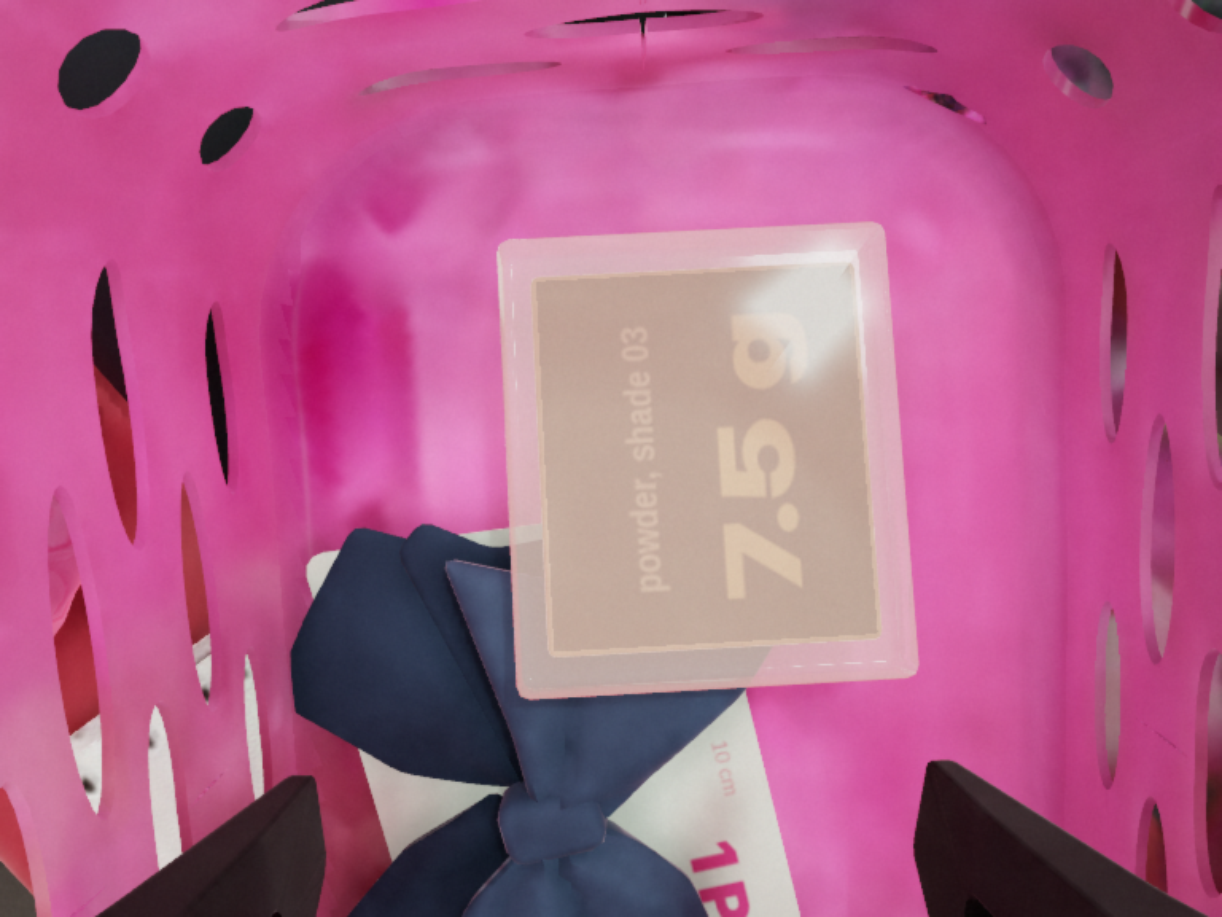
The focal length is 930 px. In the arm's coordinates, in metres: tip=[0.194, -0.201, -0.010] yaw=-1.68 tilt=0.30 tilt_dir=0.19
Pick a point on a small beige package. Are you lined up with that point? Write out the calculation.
Small beige package: pixel (680, 446)
Where the gripper would land: (636, 682)
Error right in the image ≈ 0.007 m
Error up in the image ≈ 0.040 m
Image right, in the arm's axes = (cos(yaw), sin(yaw)) = (cos(-1.68), sin(-1.68)) = (-0.109, -0.994)
Image up, in the arm's axes = (-sin(yaw), cos(yaw)) = (0.994, -0.109)
Move = error right × image right + error up × image up = 0.007 × (-0.109, -0.994) + 0.040 × (0.994, -0.109) = (0.039, -0.011) m
New position = tip + move = (0.194, -0.201) + (0.039, -0.011) = (0.233, -0.212) m
Length of the move = √(0.039² + (-0.011)²) = 0.041 m
Lined up (within 0.02 m)? 0.041 ≥ 0.02, so no
